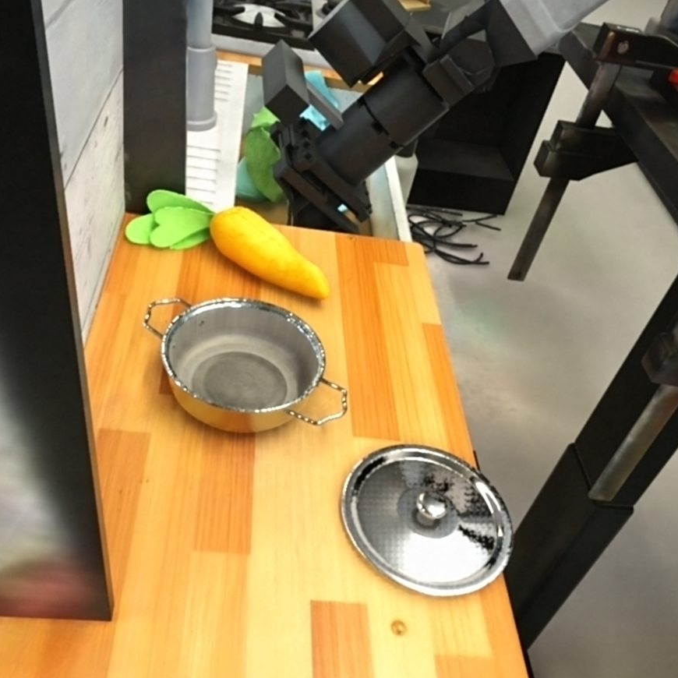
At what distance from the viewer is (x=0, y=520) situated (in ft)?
0.931

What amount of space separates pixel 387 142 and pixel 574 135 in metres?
0.166

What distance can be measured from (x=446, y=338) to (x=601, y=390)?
1.024 ft

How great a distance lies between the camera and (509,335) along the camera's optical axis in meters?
1.497

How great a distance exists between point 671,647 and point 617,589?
9.8 cm

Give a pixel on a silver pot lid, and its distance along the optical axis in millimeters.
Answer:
(414, 536), 403 millimeters

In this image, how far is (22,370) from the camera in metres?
0.232

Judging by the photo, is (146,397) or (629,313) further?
(629,313)

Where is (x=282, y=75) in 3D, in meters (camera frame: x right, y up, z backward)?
(-0.044, 0.205, -0.568)

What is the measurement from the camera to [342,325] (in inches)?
20.82

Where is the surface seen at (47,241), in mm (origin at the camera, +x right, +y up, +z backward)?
(-80, 27, -200)

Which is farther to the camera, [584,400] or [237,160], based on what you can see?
[584,400]

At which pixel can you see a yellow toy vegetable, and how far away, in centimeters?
[248, 230], 53.4 centimeters

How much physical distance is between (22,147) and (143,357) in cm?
29.6

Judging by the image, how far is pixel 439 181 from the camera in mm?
1765

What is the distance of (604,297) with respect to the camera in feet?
5.471

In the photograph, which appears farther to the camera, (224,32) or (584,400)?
(584,400)

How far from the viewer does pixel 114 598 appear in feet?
1.144

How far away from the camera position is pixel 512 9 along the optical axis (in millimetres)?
527
